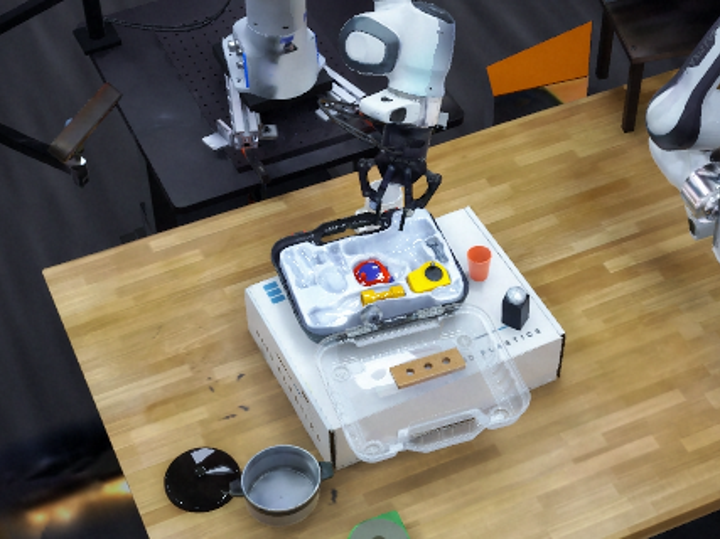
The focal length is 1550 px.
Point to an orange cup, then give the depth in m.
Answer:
[484, 253], 2.558 m

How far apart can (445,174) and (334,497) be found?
29.38 inches

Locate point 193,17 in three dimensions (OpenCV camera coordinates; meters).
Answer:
(-0.346, -0.523, 3.223)

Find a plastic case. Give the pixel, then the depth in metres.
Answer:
(358,401), 2.399 metres

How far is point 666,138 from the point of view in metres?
2.409

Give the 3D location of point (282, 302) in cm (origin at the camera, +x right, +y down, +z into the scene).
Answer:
(-12.7, 5.4, 254.5)

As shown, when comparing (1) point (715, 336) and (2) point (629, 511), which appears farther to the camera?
(1) point (715, 336)

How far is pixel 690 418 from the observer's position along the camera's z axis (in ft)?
8.239

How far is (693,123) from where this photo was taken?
2.384 metres

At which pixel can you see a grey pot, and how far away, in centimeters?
(284, 494), 242.3 centimeters

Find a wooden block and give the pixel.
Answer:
(424, 362)

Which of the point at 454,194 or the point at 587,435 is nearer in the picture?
the point at 587,435

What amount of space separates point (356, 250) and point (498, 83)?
1.357 meters

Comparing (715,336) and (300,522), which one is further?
(715,336)

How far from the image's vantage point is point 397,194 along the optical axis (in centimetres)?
278.8

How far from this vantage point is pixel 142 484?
2.444 m

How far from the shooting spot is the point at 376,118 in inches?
93.26

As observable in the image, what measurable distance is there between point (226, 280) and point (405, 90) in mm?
549

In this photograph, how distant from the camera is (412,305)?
2.492 meters

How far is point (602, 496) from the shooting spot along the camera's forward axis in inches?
95.03

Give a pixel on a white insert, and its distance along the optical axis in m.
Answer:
(333, 268), 2.537 m

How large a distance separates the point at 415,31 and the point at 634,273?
0.654 meters
